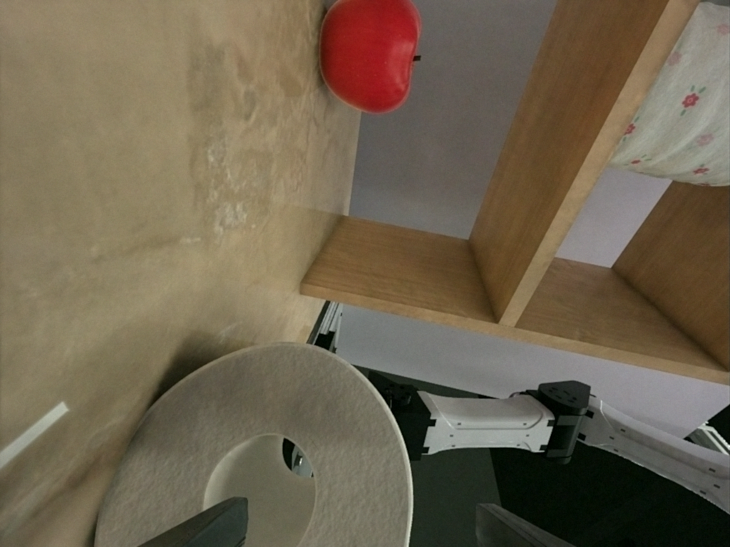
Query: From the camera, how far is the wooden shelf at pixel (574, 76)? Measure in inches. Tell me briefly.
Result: The camera sees the wooden shelf at pixel (574, 76) at a depth of 9.3 inches.
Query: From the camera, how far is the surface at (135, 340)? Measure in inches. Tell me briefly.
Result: The camera sees the surface at (135, 340) at a depth of 3.9 inches.
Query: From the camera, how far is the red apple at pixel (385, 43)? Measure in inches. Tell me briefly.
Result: The camera sees the red apple at pixel (385, 43) at a depth of 7.5 inches.
